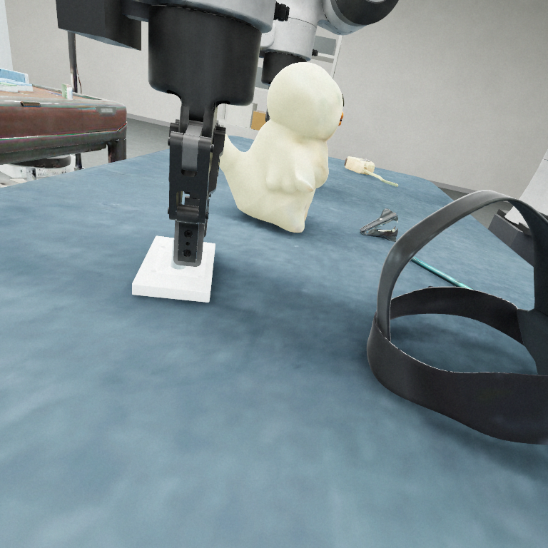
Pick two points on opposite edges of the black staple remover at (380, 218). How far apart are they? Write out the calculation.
Actual size ≈ 4.3 cm
Endpoints: (377, 236), (383, 209)
Apparent size = √((383 - 377)² + (236 - 209)²) = 28 px
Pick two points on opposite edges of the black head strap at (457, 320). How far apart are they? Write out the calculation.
Actual size ≈ 13.0 cm
Endpoints: (457, 199), (457, 420)
Apparent size = 420 - 199 = 221 px
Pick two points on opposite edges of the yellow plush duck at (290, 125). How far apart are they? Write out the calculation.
Actual size ≈ 19.2 cm
Endpoints: (249, 215), (318, 65)
Apparent size = √((318 - 249)² + (215 - 65)²) = 165 px
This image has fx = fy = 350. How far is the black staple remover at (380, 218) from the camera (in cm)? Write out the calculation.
Distance from the camera = focal length · actual size / apparent size = 350 · 4.3 / 28 = 53.8 cm
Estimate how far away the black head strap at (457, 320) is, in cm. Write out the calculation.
Distance from the camera = focal length · actual size / apparent size = 350 · 13.0 / 221 = 20.6 cm
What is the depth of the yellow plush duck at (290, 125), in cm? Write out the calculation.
Distance from the camera = focal length · actual size / apparent size = 350 · 19.2 / 165 = 40.7 cm
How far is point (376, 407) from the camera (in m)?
0.22
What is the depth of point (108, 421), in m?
0.18
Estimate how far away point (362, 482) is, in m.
0.17
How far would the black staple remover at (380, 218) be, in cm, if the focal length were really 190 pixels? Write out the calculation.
Distance from the camera = focal length · actual size / apparent size = 190 · 4.3 / 28 = 29.2 cm
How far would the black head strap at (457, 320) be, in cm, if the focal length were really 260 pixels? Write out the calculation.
Distance from the camera = focal length · actual size / apparent size = 260 · 13.0 / 221 = 15.3 cm
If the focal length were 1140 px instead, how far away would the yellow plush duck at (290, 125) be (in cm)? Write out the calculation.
Distance from the camera = focal length · actual size / apparent size = 1140 · 19.2 / 165 = 132.7 cm
